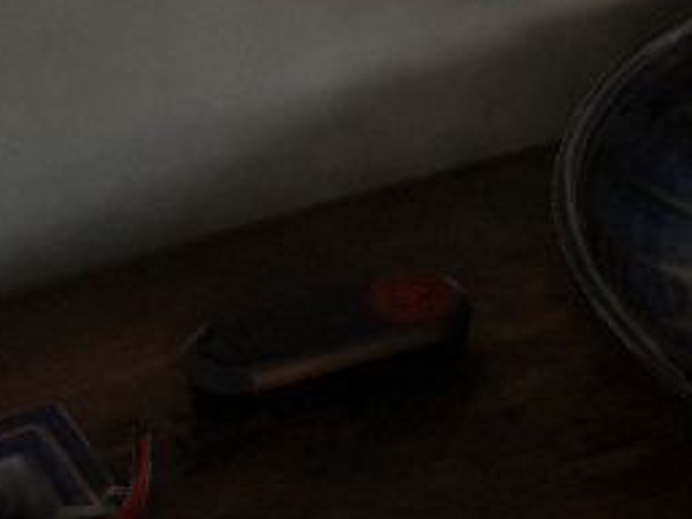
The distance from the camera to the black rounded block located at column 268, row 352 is 96.1cm.
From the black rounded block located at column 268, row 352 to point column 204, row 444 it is 3.5cm.
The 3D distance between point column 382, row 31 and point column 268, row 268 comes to 9.0cm.
